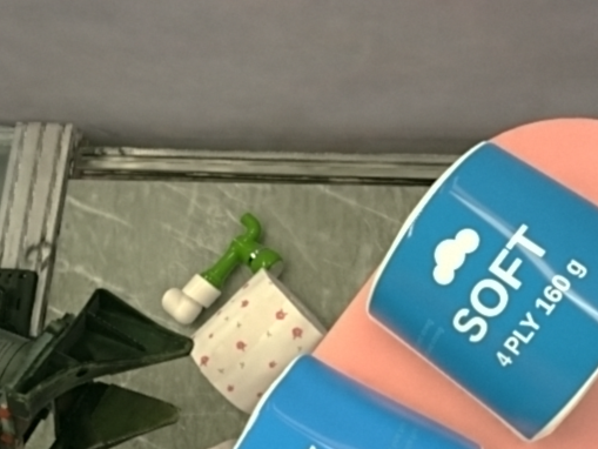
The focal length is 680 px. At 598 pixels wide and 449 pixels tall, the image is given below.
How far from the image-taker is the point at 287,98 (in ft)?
2.553

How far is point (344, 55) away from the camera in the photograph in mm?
669

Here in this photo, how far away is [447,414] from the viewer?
0.388m

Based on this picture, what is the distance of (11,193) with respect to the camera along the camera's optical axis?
0.911 metres

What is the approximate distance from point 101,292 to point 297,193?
0.381m

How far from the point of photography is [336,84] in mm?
731

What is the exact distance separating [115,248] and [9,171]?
0.649 feet

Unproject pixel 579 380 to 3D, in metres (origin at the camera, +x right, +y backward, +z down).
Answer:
(0.116, -0.281, 0.065)

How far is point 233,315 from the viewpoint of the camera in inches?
27.67

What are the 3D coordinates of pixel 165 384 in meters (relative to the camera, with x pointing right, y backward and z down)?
(-0.159, -0.799, 0.190)

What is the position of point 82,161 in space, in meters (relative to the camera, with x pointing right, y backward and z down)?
(-0.291, -0.908, -0.084)

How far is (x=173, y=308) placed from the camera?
771 millimetres

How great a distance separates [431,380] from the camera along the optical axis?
1.292 feet

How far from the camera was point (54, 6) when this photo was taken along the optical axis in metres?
0.637
